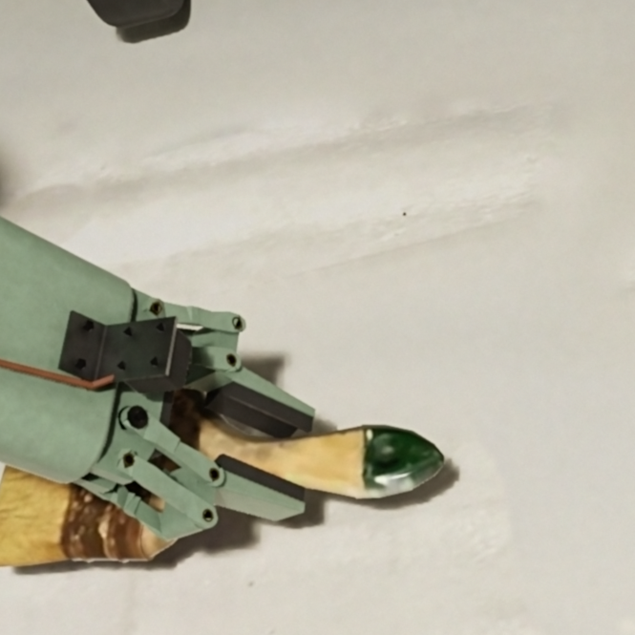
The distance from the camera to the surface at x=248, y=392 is 65.8 cm.
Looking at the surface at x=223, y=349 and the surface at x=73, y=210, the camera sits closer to the surface at x=223, y=349.
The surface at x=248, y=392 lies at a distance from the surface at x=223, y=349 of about 2.5 cm.
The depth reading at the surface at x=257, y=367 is 79.6 cm.
